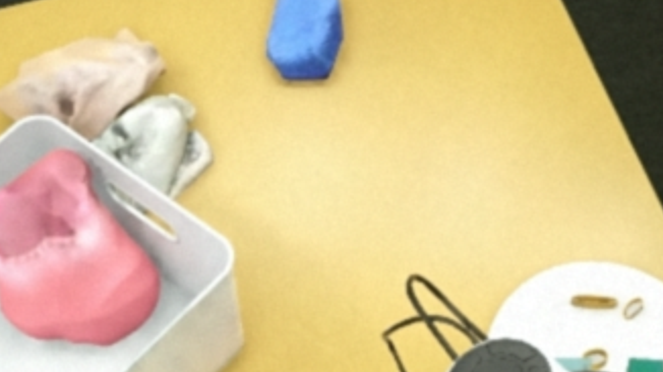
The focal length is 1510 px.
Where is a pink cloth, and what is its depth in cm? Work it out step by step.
Pixel: (104, 297)
Edges: (8, 183), (114, 343)
Size in the image = sqrt((114 - 8)^2 + (343 - 183)^2) = 192 px
True size: about 19.5 cm
Depth = focal length * true size / size in the image = 1510 * 19.5 / 192 = 153.4 cm
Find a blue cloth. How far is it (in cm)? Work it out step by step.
Pixel: (289, 41)
Edges: (272, 22), (343, 36)
Size in the image = sqrt((343 - 272)^2 + (36 - 22)^2) = 72 px
True size: about 8.6 cm
Depth = focal length * true size / size in the image = 1510 * 8.6 / 72 = 180.4 cm
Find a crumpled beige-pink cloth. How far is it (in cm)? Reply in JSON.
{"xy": [98, 66], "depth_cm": 164.4}
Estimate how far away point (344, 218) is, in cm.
162.5
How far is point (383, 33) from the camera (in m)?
1.76
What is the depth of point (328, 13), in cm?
175.6
